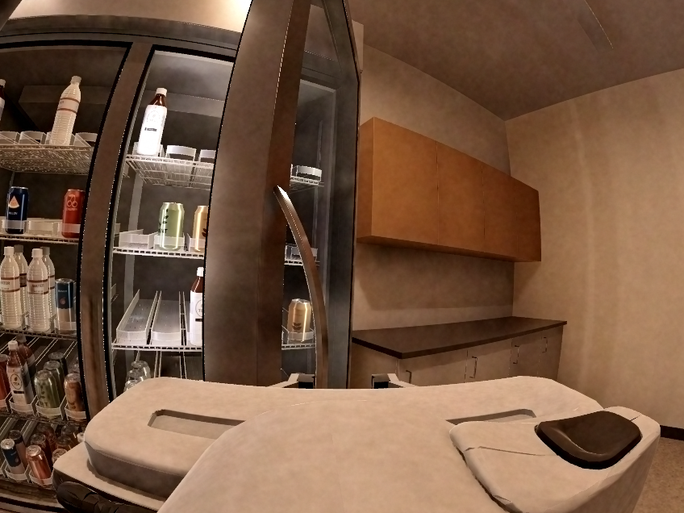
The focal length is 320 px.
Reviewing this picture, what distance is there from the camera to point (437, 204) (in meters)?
1.914

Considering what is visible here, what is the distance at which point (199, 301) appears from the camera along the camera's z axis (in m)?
0.736

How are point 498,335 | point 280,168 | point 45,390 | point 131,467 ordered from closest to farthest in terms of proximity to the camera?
point 131,467
point 280,168
point 45,390
point 498,335

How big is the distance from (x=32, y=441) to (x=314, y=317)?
1.040 m

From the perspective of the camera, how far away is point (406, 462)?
0.040 metres

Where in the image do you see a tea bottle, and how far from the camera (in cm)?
[154,114], 68.2 cm

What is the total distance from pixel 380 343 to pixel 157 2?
1.673 m

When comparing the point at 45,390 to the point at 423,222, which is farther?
the point at 423,222

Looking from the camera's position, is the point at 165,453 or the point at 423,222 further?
the point at 423,222

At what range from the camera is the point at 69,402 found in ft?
1.769

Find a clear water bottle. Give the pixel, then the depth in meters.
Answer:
(35,271), 0.516 meters

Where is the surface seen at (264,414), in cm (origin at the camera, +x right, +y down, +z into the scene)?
(-1.7, 3.4, 6.2)

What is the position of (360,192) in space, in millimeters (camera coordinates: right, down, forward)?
(107, -362, 1770)

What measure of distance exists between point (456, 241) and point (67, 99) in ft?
6.868

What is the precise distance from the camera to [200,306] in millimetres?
738

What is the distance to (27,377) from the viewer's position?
492mm

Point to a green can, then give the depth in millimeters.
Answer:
[41, 377], 510 millimeters

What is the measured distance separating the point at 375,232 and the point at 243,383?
4.866 ft

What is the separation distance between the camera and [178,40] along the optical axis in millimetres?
678

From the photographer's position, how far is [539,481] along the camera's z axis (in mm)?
35
